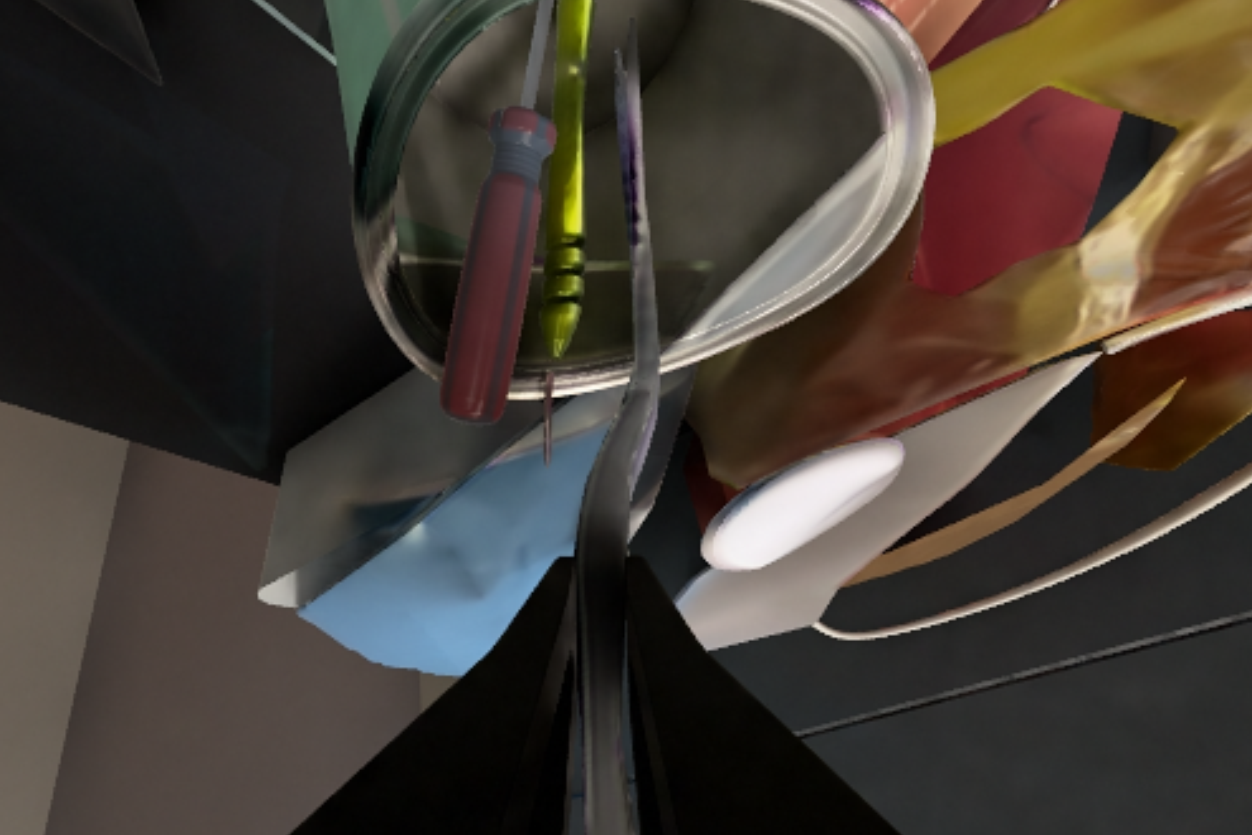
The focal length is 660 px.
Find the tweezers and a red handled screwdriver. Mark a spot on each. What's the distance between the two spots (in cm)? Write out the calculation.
Tweezers: pixel (613, 509), depth ~ 11.6 cm
Red handled screwdriver: pixel (481, 365), depth ~ 12.7 cm
Difference across the image ~ 3.6 cm
Depth difference = 12.7 - 11.6 = 1.1 cm
Straight-line distance = sqrt(difference across the image**2 + depth difference**2) = sqrt(3.6**2 + 1.1**2) = 3.8 cm
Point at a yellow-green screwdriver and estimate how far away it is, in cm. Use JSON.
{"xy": [575, 6], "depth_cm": 15.9}
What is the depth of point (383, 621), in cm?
32.8
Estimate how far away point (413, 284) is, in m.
0.13
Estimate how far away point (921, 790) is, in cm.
32.2
